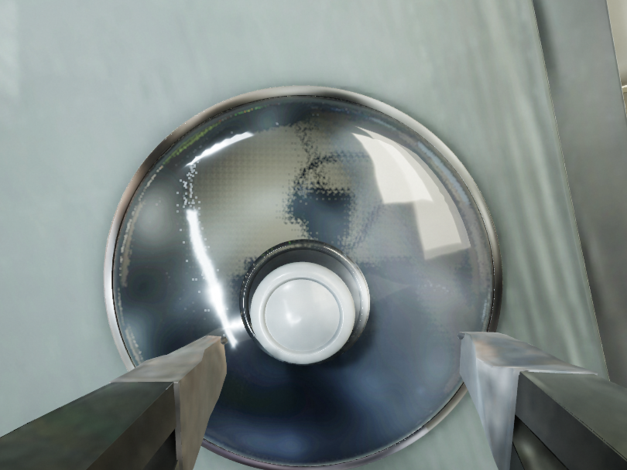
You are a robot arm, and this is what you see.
The surface at (521, 335) and the surface at (217, 371) are 10.1 centimetres apart.
Measured from the camera, the farther of the surface at (217, 371) and the surface at (556, 325) is the surface at (556, 325).
The surface at (316, 185) sits 15.0 centimetres from the camera.
The range from the camera to the surface at (411, 76) is 15.8 centimetres.
The surface at (411, 76) and the surface at (316, 185) sit about 4.4 centimetres from each other.
In camera coordinates, the surface at (78, 287) has a depth of 17.1 centimetres.
